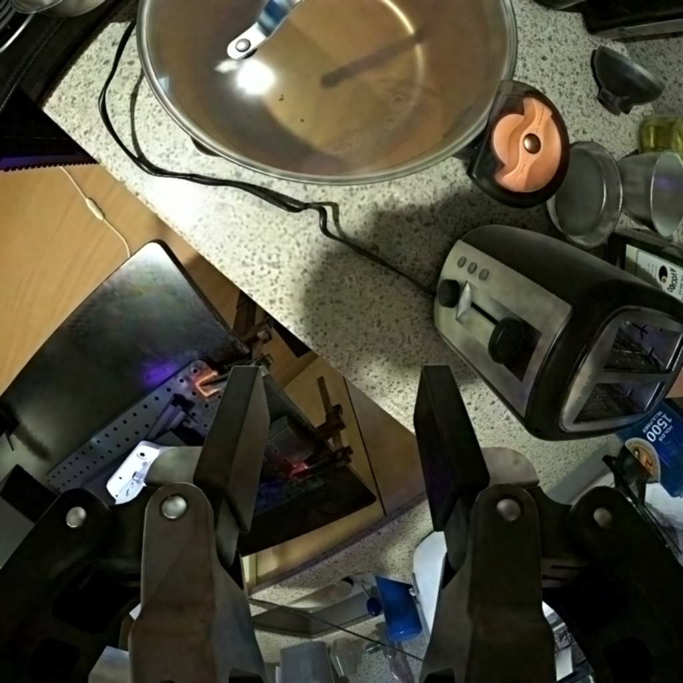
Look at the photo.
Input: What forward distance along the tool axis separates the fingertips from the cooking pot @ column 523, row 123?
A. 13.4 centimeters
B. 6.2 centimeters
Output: A.
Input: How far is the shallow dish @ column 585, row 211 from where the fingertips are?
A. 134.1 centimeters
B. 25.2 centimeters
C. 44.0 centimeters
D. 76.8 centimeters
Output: C.
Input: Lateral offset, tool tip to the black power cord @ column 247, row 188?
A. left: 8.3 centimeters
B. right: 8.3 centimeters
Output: A.
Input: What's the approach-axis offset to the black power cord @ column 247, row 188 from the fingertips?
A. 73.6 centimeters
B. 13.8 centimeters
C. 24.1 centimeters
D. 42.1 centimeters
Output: C.
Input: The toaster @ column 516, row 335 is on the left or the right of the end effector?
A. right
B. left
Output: A.
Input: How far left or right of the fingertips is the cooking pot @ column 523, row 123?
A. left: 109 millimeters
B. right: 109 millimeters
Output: B.
